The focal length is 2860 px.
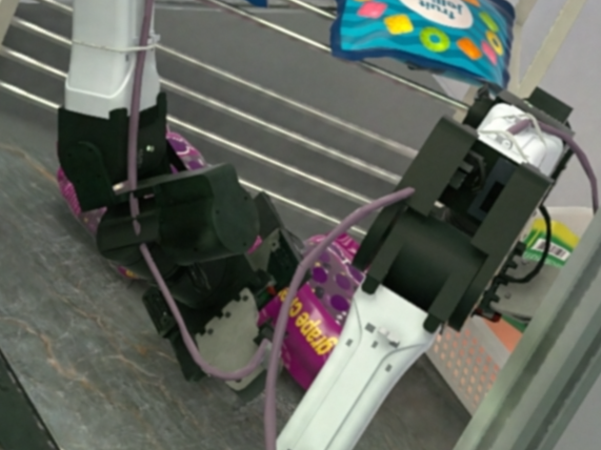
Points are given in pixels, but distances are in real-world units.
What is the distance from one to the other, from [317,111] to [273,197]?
0.551 feet

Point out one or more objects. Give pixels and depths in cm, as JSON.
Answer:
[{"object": "blue candy bag", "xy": [393, 2], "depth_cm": 250.0}, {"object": "white plastic basket", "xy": [482, 338], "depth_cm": 240.7}]

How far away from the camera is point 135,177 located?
2196 mm

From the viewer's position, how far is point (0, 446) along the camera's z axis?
2.184m

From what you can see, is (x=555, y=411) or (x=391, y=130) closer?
(x=555, y=411)

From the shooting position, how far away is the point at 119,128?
2.178 meters

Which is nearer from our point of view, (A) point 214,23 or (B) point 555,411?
(B) point 555,411

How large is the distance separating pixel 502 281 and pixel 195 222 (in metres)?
0.313

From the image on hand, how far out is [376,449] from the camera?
2388 mm

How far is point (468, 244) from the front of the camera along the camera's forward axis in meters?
2.004

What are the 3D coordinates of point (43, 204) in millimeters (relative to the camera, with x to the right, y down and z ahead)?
(-221, -18, 2466)

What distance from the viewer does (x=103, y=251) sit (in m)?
2.220

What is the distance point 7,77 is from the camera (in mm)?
2600

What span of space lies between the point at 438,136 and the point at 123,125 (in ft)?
0.949

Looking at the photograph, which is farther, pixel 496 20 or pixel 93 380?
pixel 496 20

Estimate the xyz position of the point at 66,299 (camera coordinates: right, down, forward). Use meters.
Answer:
(-0.194, 0.061, 2.373)

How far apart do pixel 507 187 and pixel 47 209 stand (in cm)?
58.6

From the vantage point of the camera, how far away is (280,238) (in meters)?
2.283
